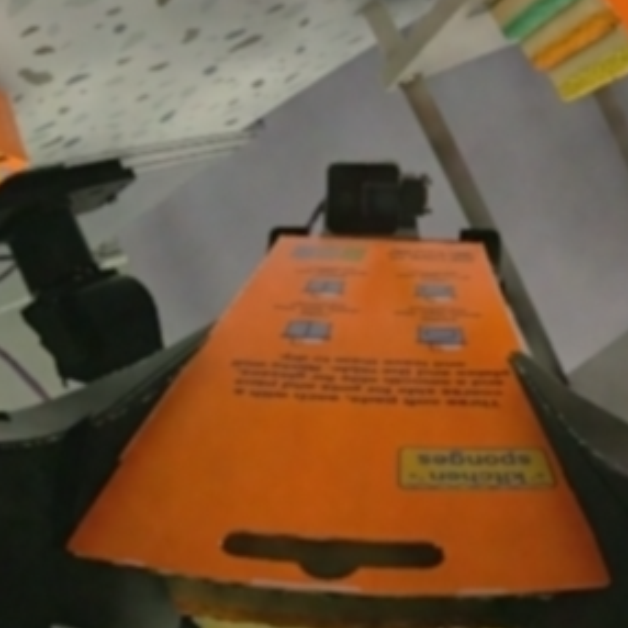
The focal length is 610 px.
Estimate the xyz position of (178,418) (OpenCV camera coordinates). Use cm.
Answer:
(-2.4, 1.8, 10.3)

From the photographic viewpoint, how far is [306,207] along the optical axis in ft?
2.231

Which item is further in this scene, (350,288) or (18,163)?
(18,163)

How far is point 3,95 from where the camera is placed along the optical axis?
0.274 m

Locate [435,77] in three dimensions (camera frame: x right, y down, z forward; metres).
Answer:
(0.117, -0.234, 0.558)

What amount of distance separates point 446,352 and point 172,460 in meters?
0.063

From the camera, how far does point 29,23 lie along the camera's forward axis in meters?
0.231

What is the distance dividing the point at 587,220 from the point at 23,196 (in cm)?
49.6

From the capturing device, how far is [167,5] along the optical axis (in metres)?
0.281

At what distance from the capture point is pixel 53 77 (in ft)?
0.973

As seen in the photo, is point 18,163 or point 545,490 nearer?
point 545,490

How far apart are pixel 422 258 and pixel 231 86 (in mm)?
340

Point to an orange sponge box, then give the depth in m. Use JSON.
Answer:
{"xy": [293, 438], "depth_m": 0.098}

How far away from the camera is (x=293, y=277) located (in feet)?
0.570

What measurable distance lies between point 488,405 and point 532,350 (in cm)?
36.3

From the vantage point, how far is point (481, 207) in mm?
424

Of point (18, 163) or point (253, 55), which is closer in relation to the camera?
point (18, 163)

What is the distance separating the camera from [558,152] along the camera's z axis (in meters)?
0.526
